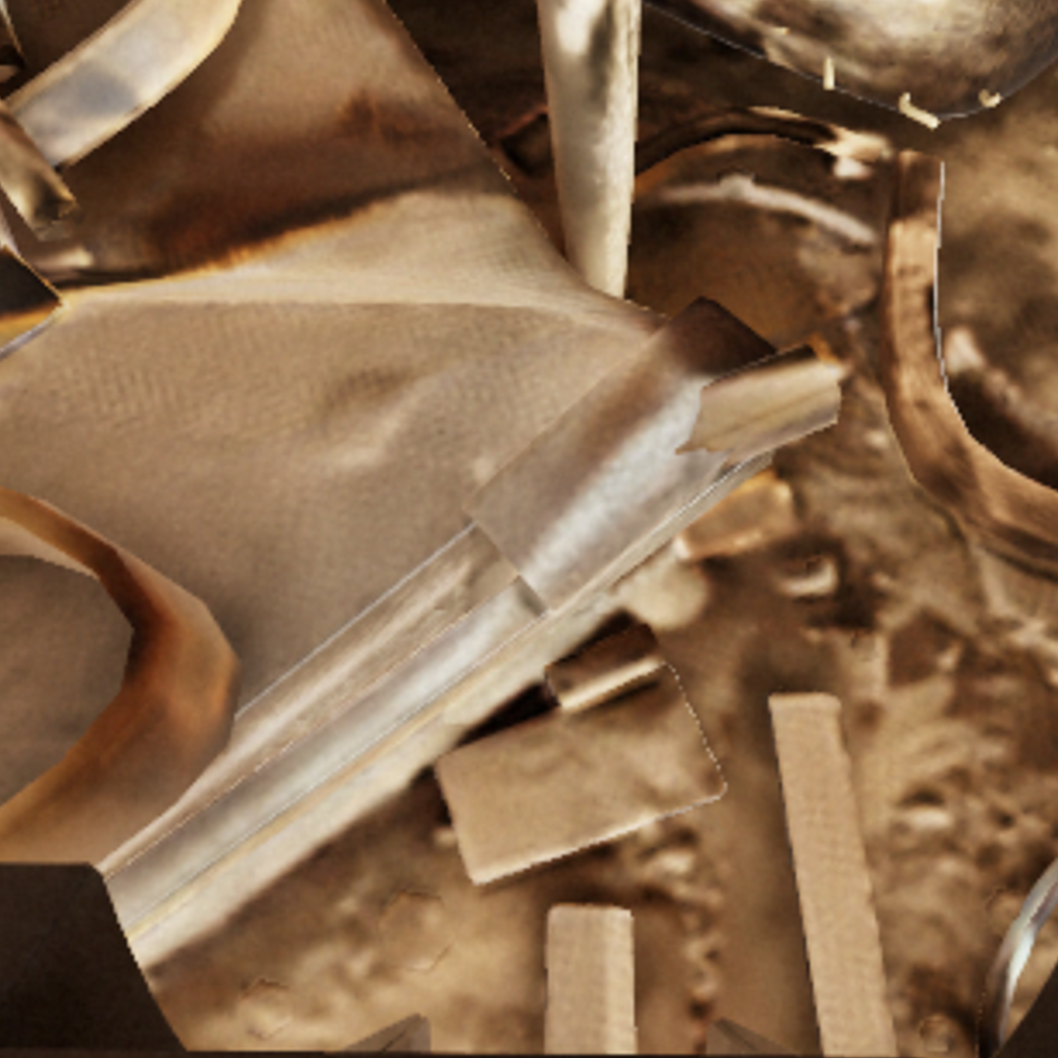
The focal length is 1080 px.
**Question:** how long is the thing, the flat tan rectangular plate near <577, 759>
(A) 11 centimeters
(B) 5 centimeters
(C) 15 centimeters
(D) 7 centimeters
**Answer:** (B) 5 centimeters

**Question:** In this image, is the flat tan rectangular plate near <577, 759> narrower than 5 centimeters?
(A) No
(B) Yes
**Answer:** (B) Yes

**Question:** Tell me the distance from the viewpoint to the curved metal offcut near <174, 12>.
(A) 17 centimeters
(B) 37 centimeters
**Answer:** (A) 17 centimeters

